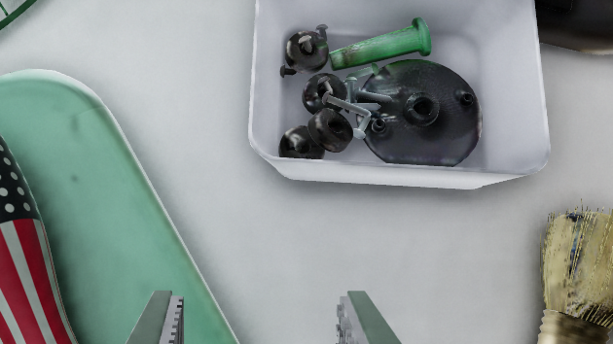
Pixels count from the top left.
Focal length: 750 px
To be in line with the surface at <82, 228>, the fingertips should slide 0.06 m left.
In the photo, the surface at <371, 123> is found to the right of the gripper.
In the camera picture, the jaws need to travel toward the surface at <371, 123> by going up.
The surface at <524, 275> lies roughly 0.14 m from the fingertips.
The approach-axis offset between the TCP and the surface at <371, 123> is 0.12 m.
